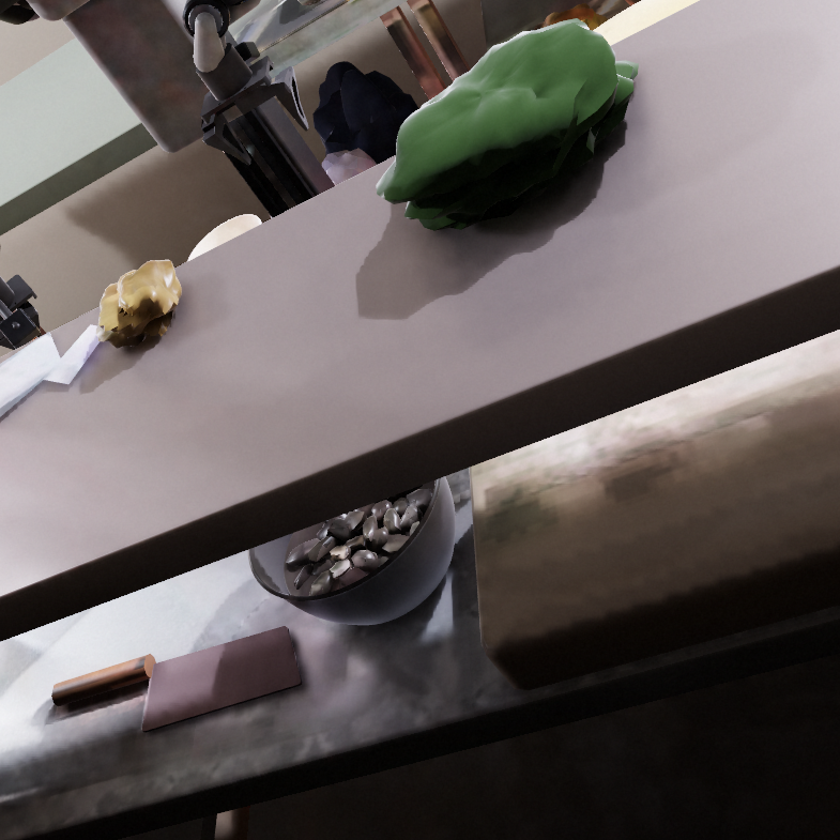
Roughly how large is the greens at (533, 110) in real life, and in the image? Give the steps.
Physical size ≈ 17.7 cm
Edges: (405, 217), (610, 46)
Size in pixels = sqrt((610 - 405)^2 + (217 - 46)^2) = 267 px
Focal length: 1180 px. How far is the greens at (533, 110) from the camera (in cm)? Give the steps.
Depth = focal length * physical size / size in pixels = 1180 * 17.7 / 267 = 78.2 cm
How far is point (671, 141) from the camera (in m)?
0.777
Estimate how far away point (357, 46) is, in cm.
321.2
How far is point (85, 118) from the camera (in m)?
2.509
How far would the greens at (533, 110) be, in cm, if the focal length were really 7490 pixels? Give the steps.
Depth = focal length * physical size / size in pixels = 7490 * 17.7 / 267 = 496.5 cm
